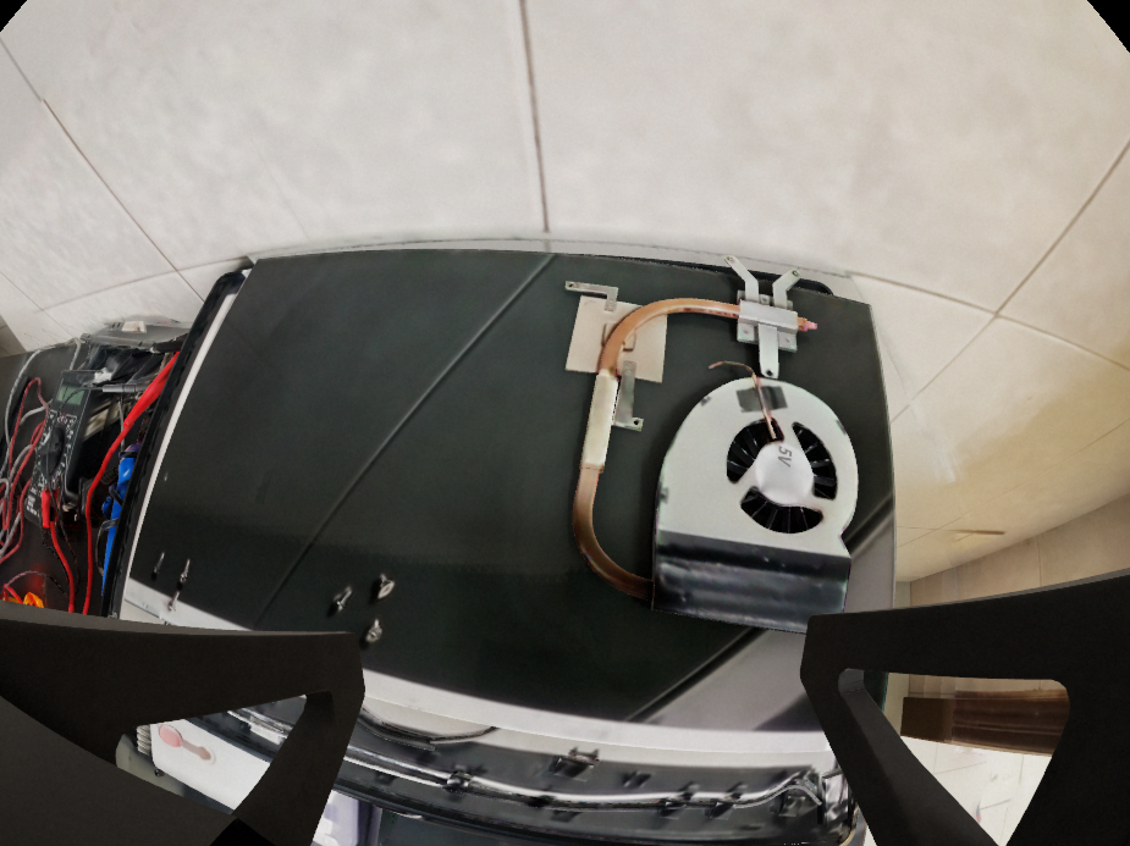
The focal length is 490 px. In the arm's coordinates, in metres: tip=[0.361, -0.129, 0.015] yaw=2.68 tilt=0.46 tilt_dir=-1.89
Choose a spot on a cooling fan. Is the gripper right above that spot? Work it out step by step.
Cooling fan: at (712, 553)
Spot straight below the gripper: (589, 662)
Gap right in the image ≈ 0.040 m
Gap up in the image ≈ 0.032 m
Image right, in the arm's axes = (cos(yaw), sin(yaw)) = (cos(2.68), sin(2.68)) = (-0.895, 0.445)
Image up, in the arm's axes = (-sin(yaw), cos(yaw)) = (-0.445, -0.895)
Move = gap right × image right + gap up × image up = 0.040 × (-0.895, 0.445) + 0.032 × (-0.445, -0.895) = (-0.050, -0.011) m
New position = tip + move = (0.361, -0.129) + (-0.050, -0.011) = (0.311, -0.140) m
Distance to move = √((-0.050)² + (-0.011)²) = 0.051 m
Lined up (within 0.02 m)? 0.051 ≥ 0.02, so no
